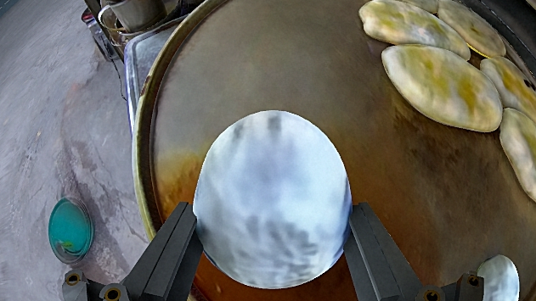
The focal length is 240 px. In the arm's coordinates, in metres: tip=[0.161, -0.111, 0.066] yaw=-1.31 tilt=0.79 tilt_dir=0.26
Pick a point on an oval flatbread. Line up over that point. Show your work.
Oval flatbread: at (444, 102)
Going straight down, the gripper lands at: (274, 221)
Offset right in the image ~ 0.169 m
Offset up in the image ~ 0.098 m
Image right, in the arm's axes = (cos(yaw), sin(yaw)) = (cos(-1.31), sin(-1.31)) = (0.258, -0.966)
Image up, in the arm's axes = (-sin(yaw), cos(yaw)) = (0.966, 0.258)
Move = offset right * image right + offset up * image up = 0.169 * (0.258, -0.966) + 0.098 * (0.966, 0.258) = (0.138, -0.138) m
Target = tip + move = (0.161, -0.111) + (0.138, -0.138) = (0.299, -0.249) m
Distance to move = sqrt(0.138**2 + (-0.138)**2) = 0.195 m
Lined up already (within 0.02 m)? 0.195 >= 0.02, so no
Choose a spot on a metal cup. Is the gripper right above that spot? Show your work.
Metal cup: at (142, 10)
Going straight down, the gripper lands at: (274, 221)
Offset right in the image ~ -0.219 m
Offset up in the image ~ 0.309 m
Image right, in the arm's axes = (cos(yaw), sin(yaw)) = (cos(-1.31), sin(-1.31)) = (0.258, -0.966)
Image up, in the arm's axes = (-sin(yaw), cos(yaw)) = (0.966, 0.258)
Move = offset right * image right + offset up * image up = -0.219 * (0.258, -0.966) + 0.309 * (0.966, 0.258) = (0.242, 0.291) m
Target = tip + move = (0.161, -0.111) + (0.242, 0.291) = (0.403, 0.180) m
Distance to move = sqrt(0.242**2 + 0.291**2) = 0.378 m
Lined up (within 0.02 m)? 0.378 >= 0.02, so no
